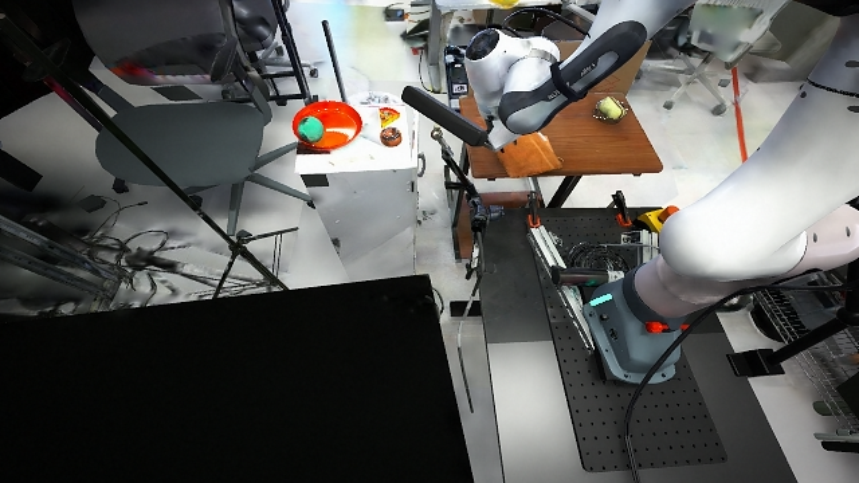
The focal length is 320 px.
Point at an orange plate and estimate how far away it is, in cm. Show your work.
Pixel: (334, 126)
Edge pixels: (292, 125), (362, 125)
Apparent span = 362 - 292 = 70 px
Actual span ≈ 18.6 cm
Distance from the camera = focal length × actual span / apparent span = 320 × 18.6 / 70 = 85.0 cm
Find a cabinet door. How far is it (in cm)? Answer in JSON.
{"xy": [415, 185], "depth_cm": 90.9}
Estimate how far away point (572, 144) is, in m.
1.029
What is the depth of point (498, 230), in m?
0.913
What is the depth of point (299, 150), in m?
0.856
